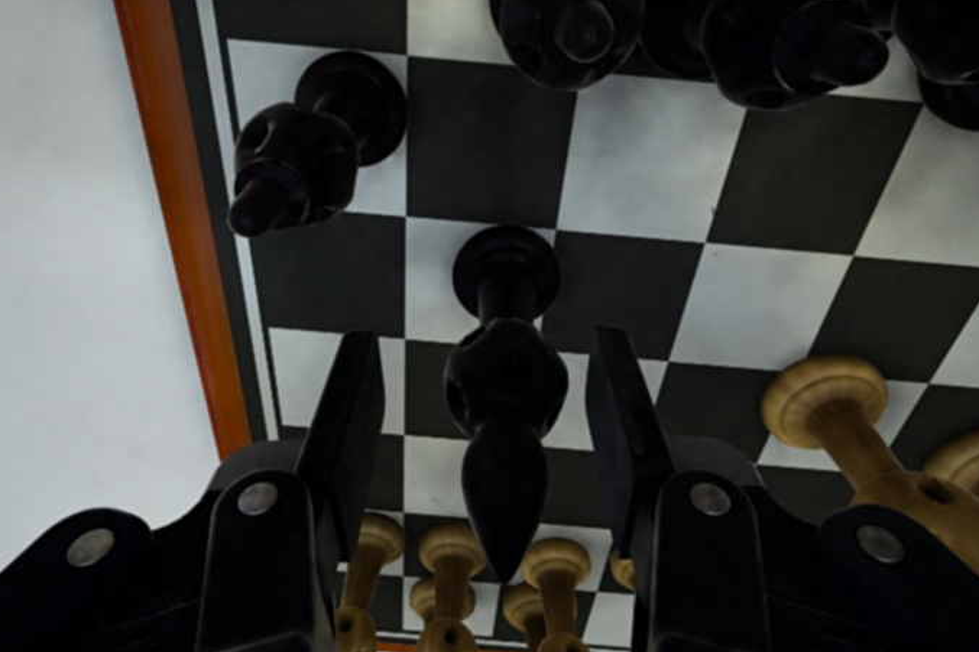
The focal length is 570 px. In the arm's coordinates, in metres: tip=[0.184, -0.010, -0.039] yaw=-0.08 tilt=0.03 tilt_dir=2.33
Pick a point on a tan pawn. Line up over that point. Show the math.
Tan pawn: pixel (454, 552)
Where the gripper would land: (488, 261)
Offset right in the image ≈ -0.012 m
Offset up in the image ≈ -0.115 m
Image right, in the arm's axes = (cos(yaw), sin(yaw)) = (cos(-0.08), sin(-0.08)) = (0.997, -0.080)
Image up, in the arm's axes = (-sin(yaw), cos(yaw)) = (0.080, 0.997)
Move = offset right × image right + offset up × image up = -0.012 × (0.997, -0.080) + (-0.115) × (0.080, 0.997) = (-0.021, -0.114) m
Goal = tip + move = (0.184, -0.010) + (-0.021, -0.114) = (0.163, -0.124) m
Distance to move = √((-0.021)² + (-0.114)²) = 0.116 m
Already lined up (within 0.02 m)? 0.116 ≥ 0.02, so no
